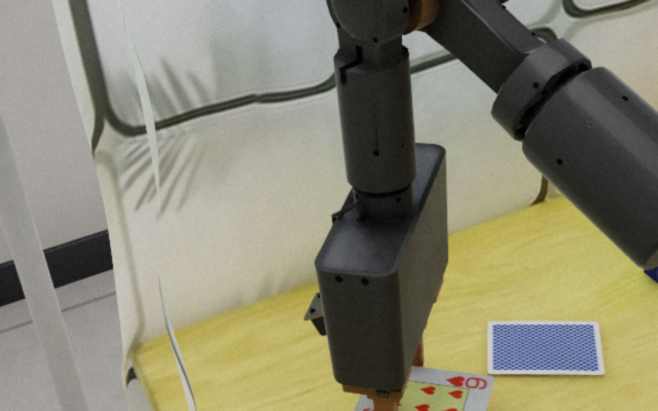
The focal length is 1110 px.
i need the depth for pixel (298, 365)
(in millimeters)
865
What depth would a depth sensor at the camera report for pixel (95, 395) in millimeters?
1964
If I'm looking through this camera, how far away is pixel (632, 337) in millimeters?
854
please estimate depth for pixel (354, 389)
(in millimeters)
675
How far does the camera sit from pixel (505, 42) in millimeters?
569
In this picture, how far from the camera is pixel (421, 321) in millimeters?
683
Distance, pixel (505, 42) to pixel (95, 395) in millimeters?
1542
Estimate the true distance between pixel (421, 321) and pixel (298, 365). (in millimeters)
206
